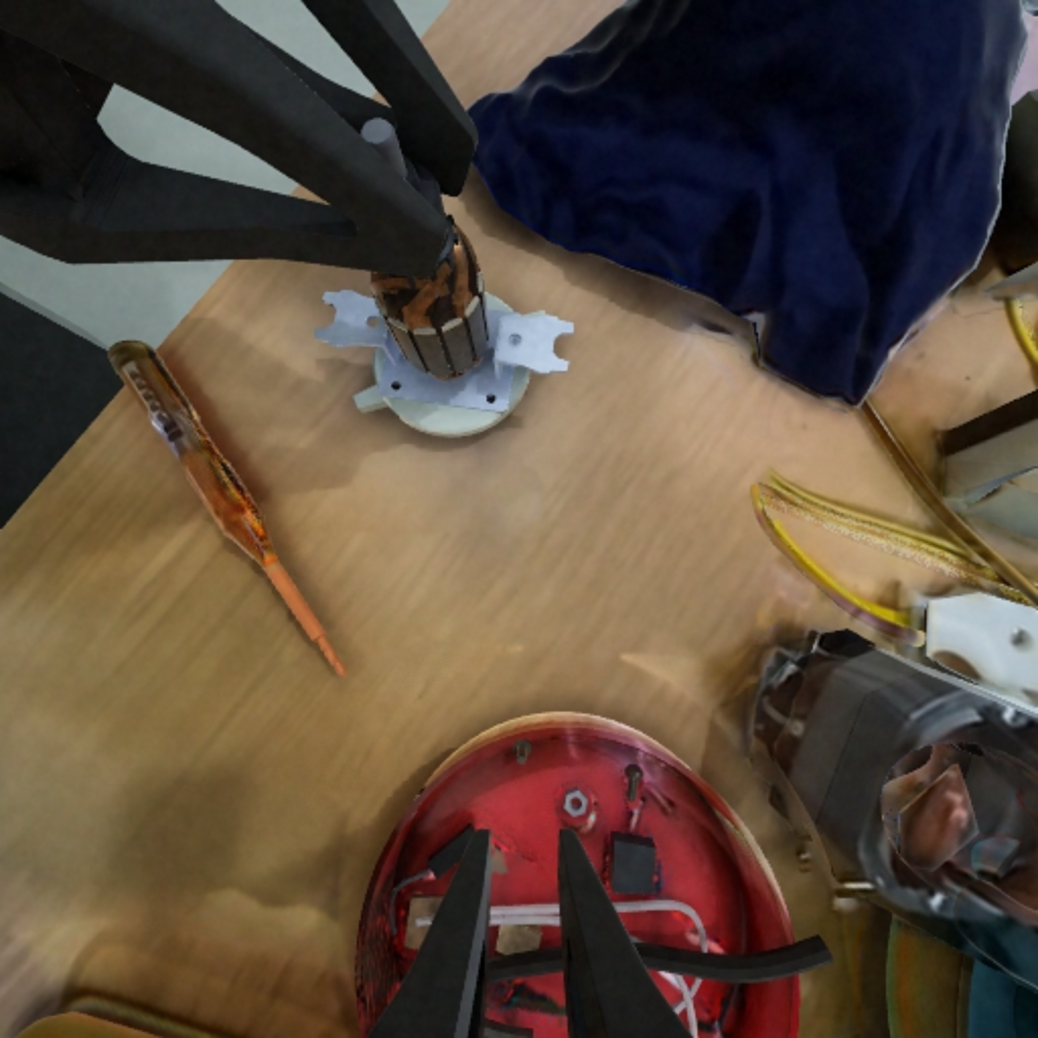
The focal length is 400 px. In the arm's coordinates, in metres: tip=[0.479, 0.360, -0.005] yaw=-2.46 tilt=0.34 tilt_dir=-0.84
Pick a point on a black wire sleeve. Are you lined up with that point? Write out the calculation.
Black wire sleeve: pixel (736, 968)
Where the gripper would land: (525, 764)
Offset right in the picture ≈ 0.052 m
Offset up in the picture ≈ -0.039 m
Picture right, in the arm's axes = (cos(yaw), sin(yaw)) = (cos(-2.46), sin(-2.46)) = (-0.777, -0.630)
Picture up, in the arm's axes = (-sin(yaw), cos(yaw)) = (0.630, -0.777)
Move = offset right × picture right + offset up × picture up = 0.052 × (-0.777, -0.630) + (-0.039) × (0.630, -0.777) = (-0.065, -0.002) m
New position = tip + move = (0.479, 0.360) + (-0.065, -0.002) = (0.414, 0.358) m
Distance to move = √((-0.065)² + (-0.002)²) = 0.065 m
Lined up (within 0.02 m)? 0.065 ≥ 0.02, so no
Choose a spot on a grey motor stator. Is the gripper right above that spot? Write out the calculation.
Grey motor stator: pixel (974, 734)
Where the gripper would land: (525, 764)
Offset right in the picture ≈ 0.102 m
Offset up in the picture ≈ 0.022 m
Picture right, in the arm's axes = (cos(yaw), sin(yaw)) = (cos(-2.46), sin(-2.46)) = (-0.777, -0.630)
Picture up, in the arm's axes = (-sin(yaw), cos(yaw)) = (0.630, -0.777)
Move = offset right × picture right + offset up × picture up = 0.102 × (-0.777, -0.630) + 0.022 × (0.630, -0.777) = (-0.065, -0.081) m
New position = tip + move = (0.479, 0.360) + (-0.065, -0.081) = (0.414, 0.279) m
Distance to move = √((-0.065)² + (-0.081)²) = 0.104 m
Lined up (within 0.02 m)? 0.104 ≥ 0.02, so no
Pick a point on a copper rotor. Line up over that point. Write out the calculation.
Copper rotor: pixel (432, 325)
Where the gripper would land: (525, 764)
Offset right in the picture ≈ -0.023 m
Offset up in the picture ≈ 0.121 m
Picture right, in the arm's axes = (cos(yaw), sin(yaw)) = (cos(-2.46), sin(-2.46)) = (-0.777, -0.630)
Picture up, in the arm's axes = (-sin(yaw), cos(yaw)) = (0.630, -0.777)
Move = offset right × picture right + offset up × picture up = -0.023 × (-0.777, -0.630) + 0.121 × (0.630, -0.777) = (0.094, -0.080) m
New position = tip + move = (0.479, 0.360) + (0.094, -0.080) = (0.573, 0.280) m
Distance to move = √(0.094² + (-0.080)²) = 0.123 m
Lined up to begin with (within 0.02 m)? 0.123 ≥ 0.02, so no
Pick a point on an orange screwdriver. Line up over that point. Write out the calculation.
Orange screwdriver: pixel (183, 418)
Where the gripper would land: (525, 764)
Offset right in the picture ≈ -0.116 m
Offset up in the picture ≈ 0.111 m
Picture right, in the arm's axes = (cos(yaw), sin(yaw)) = (cos(-2.46), sin(-2.46)) = (-0.777, -0.630)
Picture up, in the arm's axes = (-sin(yaw), cos(yaw)) = (0.630, -0.777)
Move = offset right × picture right + offset up × picture up = -0.116 × (-0.777, -0.630) + 0.111 × (0.630, -0.777) = (0.160, -0.013) m
New position = tip + move = (0.479, 0.360) + (0.160, -0.013) = (0.639, 0.347) m
Distance to move = √(0.160² + (-0.013)²) = 0.161 m
Lined up to begin with (within 0.02 m)? 0.161 ≥ 0.02, so no
